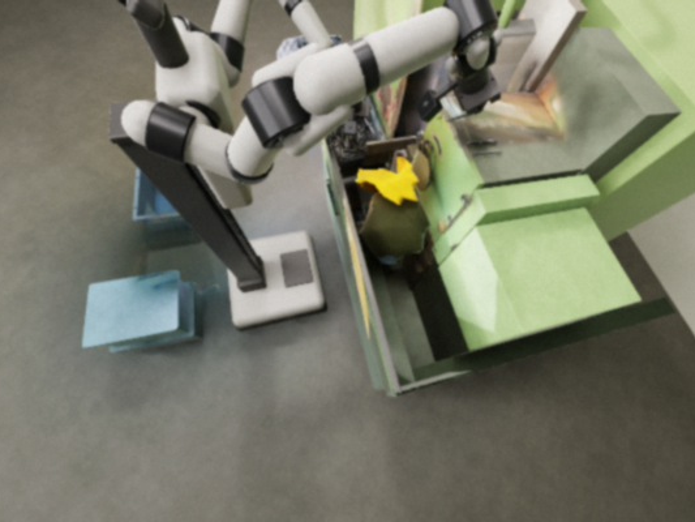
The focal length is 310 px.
### is the camera less than 0.6 m away from the light blue crate at (x=110, y=309)
No.

### Looking at this photo, what's the depth of point (x=333, y=426)? (Unit: m) Just the number.
1.57

### between point (x=376, y=52) and the yellow cloth rag at (x=398, y=191) which is further from camera
yellow cloth rag at (x=398, y=191)

